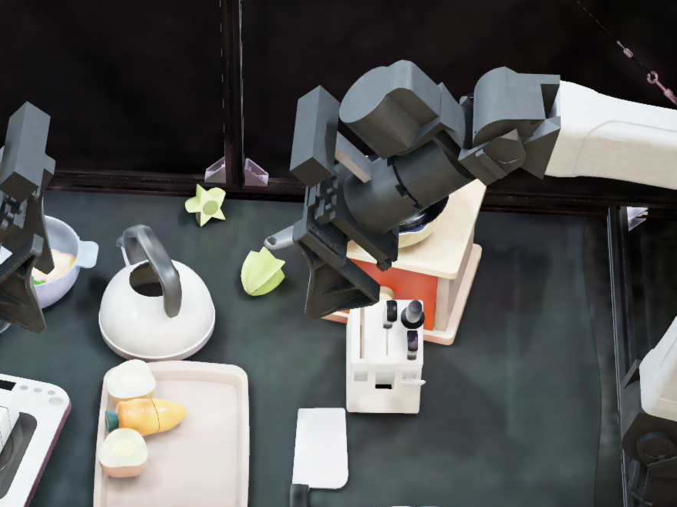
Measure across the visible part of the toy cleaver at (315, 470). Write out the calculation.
Actual size ≈ 5.4 cm
Edges: (293, 468), (347, 473)
Size in pixels = √((347 − 293)² + (473 − 468)²) = 54 px
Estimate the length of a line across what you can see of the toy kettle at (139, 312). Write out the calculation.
Actual size ≈ 11.7 cm
Edges: (107, 345), (186, 266)
Size in pixels = √((186 − 107)² + (345 − 266)²) = 112 px
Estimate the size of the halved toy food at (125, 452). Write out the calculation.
Actual size ≈ 4.8 cm
Edges: (98, 452), (147, 452)
Size in pixels = 147 − 98 = 49 px
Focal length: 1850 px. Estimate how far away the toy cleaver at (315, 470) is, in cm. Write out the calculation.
Depth = focal length × actual size / size in pixels = 1850 × 5.4 / 54 = 185.0 cm
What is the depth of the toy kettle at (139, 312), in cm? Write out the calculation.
Depth = focal length × actual size / size in pixels = 1850 × 11.7 / 112 = 193.3 cm
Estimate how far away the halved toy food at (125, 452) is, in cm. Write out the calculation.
Depth = focal length × actual size / size in pixels = 1850 × 4.8 / 49 = 181.2 cm
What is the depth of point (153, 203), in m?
2.12
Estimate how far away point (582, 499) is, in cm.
182.0
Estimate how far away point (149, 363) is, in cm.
192.7
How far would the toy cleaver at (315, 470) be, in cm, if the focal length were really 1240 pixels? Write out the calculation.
Depth = focal length × actual size / size in pixels = 1240 × 5.4 / 54 = 124.0 cm
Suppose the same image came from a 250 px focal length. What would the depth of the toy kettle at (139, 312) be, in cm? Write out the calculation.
Depth = focal length × actual size / size in pixels = 250 × 11.7 / 112 = 26.1 cm
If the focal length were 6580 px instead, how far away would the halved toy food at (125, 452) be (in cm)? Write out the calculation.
Depth = focal length × actual size / size in pixels = 6580 × 4.8 / 49 = 644.6 cm
